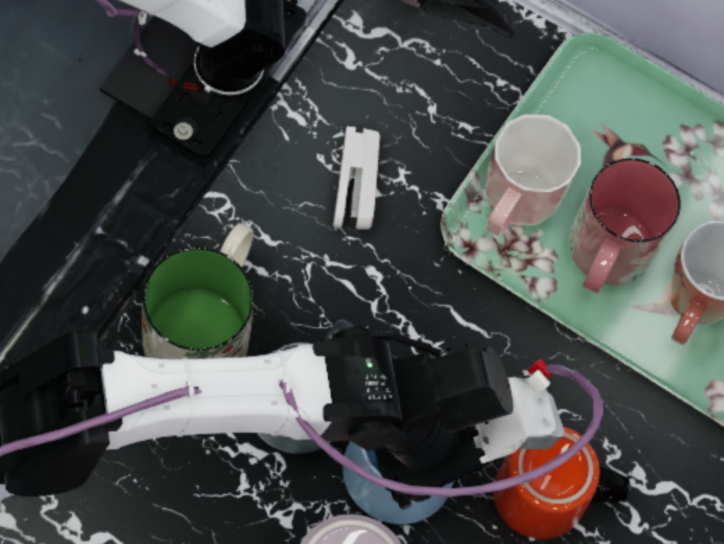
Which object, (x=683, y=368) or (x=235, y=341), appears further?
(x=683, y=368)

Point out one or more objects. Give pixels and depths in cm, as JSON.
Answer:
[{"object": "white stapler", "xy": [367, 149], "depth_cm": 209.3}, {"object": "cream mug", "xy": [213, 304], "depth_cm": 203.2}, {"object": "pink patterned mug", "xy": [612, 255], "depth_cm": 197.6}]

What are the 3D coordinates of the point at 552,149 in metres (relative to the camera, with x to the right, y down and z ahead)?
(0.187, -0.120, 2.069)

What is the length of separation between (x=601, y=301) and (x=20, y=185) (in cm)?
58.5

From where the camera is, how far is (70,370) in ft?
5.34

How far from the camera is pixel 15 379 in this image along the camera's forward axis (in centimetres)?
162.4

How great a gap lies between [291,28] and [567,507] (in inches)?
22.92

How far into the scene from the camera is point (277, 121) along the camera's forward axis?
2126 millimetres

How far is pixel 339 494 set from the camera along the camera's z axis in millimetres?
1985

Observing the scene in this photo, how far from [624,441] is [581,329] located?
118 mm

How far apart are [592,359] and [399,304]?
19.5 centimetres

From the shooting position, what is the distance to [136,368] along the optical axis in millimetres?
1587

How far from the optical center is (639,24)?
2224mm

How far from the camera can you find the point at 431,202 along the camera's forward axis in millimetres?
2108

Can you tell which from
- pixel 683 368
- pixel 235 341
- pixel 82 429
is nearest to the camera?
pixel 82 429

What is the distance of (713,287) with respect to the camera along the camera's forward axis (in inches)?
82.17

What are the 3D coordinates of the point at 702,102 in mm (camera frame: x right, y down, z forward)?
(349, -174, 2163)

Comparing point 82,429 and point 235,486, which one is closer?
point 82,429
